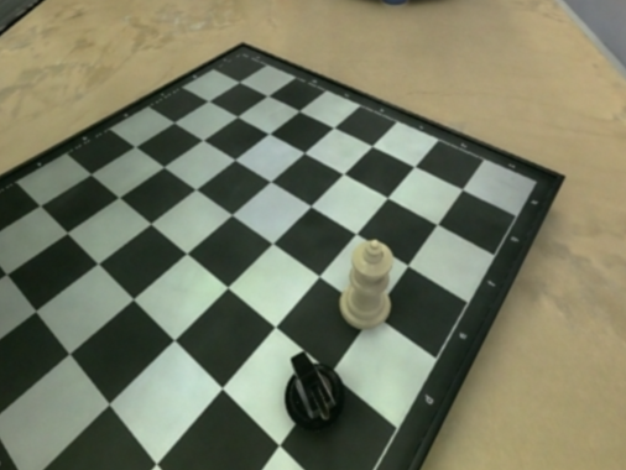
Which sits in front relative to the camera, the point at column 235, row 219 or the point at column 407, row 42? Weighing the point at column 235, row 219 against the point at column 407, row 42 for camera distance, the nearer is the point at column 235, row 219.
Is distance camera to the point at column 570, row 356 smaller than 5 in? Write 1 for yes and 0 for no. 0
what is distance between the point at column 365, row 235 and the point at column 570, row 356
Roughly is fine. distance from the point at column 365, row 235 to the point at column 570, row 356 is roughly 5 in
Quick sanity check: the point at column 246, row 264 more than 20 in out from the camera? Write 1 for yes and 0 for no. 0
